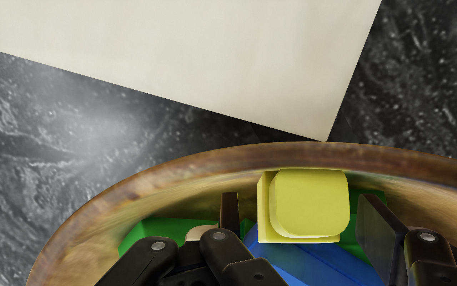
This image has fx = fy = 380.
Question: Determine which is closer to the fingertips between point 49,230 and point 98,255.
Answer: point 98,255

Question: Lateral offset, tool tip to point 347,226? Measure in mm. Positive means left.
Answer: -36

Question: How much reach is still needed along the approach axis to get level with point 347,226? Measure in mm.
Answer: 35

